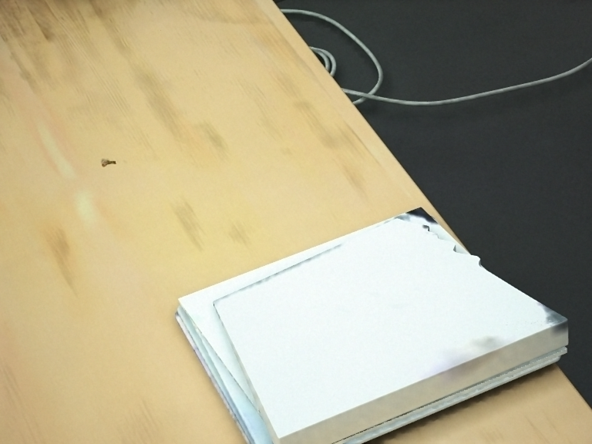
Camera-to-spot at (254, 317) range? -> 2.11 m.
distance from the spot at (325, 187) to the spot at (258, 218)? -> 0.09 m.
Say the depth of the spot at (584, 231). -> 3.71 m.
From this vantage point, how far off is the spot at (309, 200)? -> 2.32 m.
